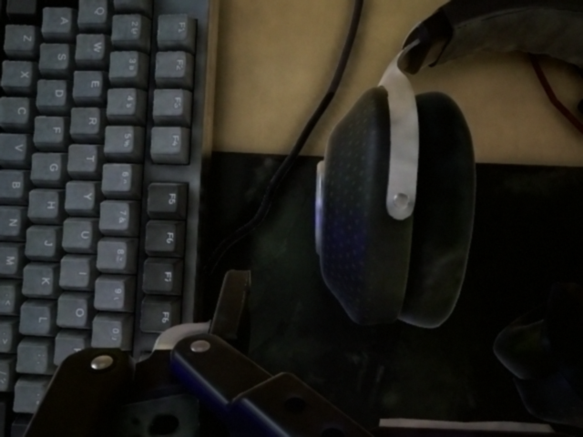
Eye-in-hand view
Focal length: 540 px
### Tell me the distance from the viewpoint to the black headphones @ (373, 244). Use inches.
7.9 inches.

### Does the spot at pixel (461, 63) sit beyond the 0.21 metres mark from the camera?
Yes.

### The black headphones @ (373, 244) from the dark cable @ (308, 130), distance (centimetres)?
11.4 centimetres.

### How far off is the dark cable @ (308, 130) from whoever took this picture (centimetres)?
29.6 centimetres.

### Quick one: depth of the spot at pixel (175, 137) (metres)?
0.263 metres.

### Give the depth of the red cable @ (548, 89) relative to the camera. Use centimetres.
30.2 centimetres.

